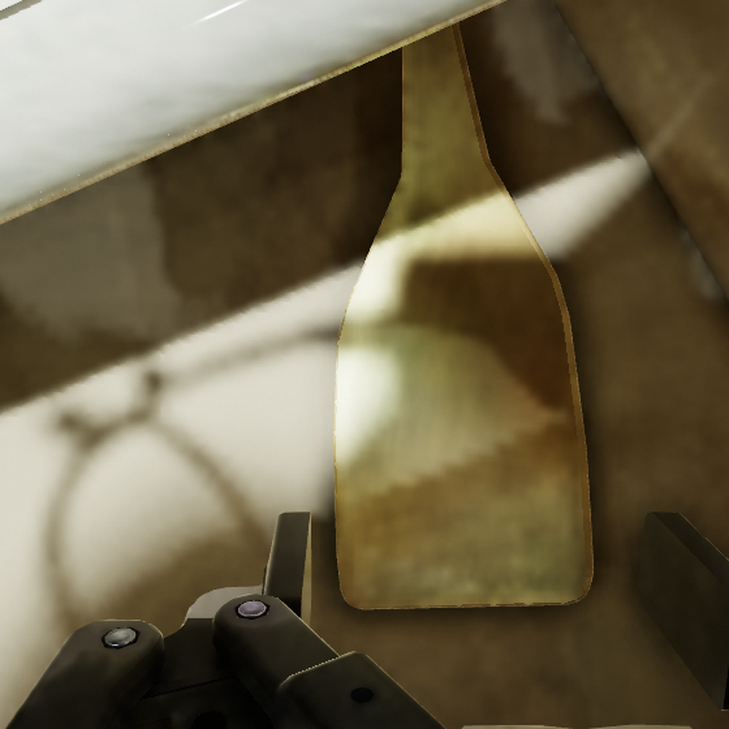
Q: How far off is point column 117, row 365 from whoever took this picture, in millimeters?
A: Somewhere near 214 millimeters.
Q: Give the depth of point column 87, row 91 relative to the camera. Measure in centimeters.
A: The camera is 7.7 centimeters from point column 87, row 91.
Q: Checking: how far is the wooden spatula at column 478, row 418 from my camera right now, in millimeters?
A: Maybe 176 millimeters.
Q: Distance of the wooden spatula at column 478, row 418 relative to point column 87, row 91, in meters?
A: The distance is about 0.122 meters.
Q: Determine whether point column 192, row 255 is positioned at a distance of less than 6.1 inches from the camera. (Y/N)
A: N.
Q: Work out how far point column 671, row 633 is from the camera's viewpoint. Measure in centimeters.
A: Roughly 14.4 centimeters from the viewpoint.
